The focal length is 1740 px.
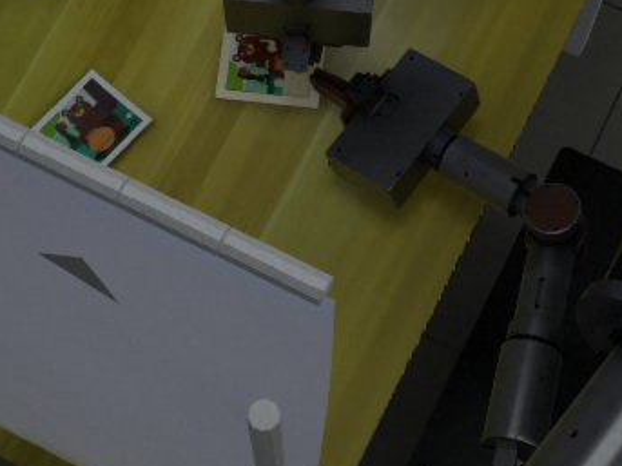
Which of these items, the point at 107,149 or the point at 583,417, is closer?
the point at 583,417

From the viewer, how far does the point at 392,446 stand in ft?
8.039

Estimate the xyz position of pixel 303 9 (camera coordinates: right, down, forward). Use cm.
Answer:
(-0.7, -21.4, 166.1)

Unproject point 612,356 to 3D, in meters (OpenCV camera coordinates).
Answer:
(0.213, 0.087, 1.233)

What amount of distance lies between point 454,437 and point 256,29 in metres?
0.613

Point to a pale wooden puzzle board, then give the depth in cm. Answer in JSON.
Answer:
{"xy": [296, 87], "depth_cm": 181.3}

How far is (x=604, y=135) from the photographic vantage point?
8.498 ft

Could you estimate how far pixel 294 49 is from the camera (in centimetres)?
172.0

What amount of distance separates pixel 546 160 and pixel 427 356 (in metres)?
0.350

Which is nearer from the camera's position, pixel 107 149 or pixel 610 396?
pixel 610 396

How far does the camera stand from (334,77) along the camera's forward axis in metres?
1.774

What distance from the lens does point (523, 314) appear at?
1.643 m

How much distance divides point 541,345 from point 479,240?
93.0 cm

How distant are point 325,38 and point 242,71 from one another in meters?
0.131

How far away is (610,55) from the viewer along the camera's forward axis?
8.625 ft

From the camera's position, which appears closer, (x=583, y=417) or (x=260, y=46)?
(x=583, y=417)

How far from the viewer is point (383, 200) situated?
5.669ft

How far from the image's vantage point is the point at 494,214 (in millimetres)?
2553
